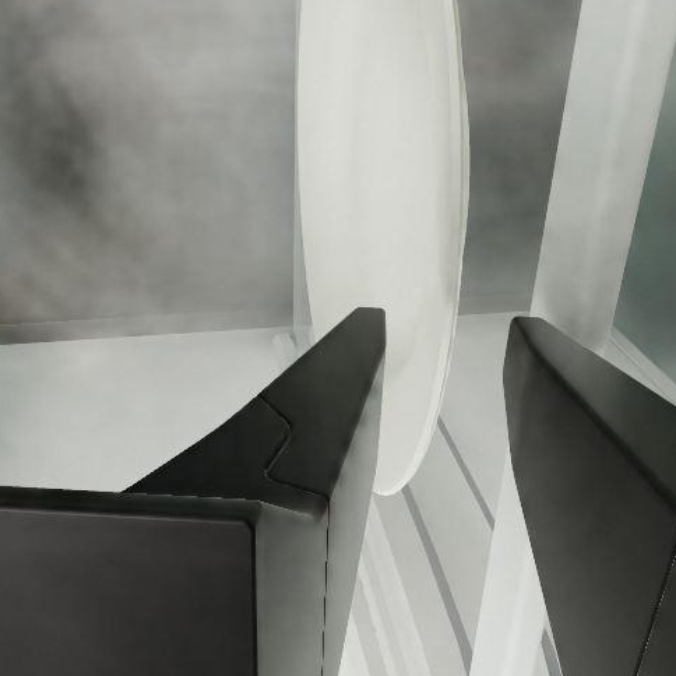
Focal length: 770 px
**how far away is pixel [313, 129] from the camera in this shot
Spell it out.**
Two hundred forty-two millimetres

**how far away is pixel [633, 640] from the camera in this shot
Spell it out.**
Sixty-eight millimetres

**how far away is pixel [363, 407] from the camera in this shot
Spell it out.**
Seventy-six millimetres

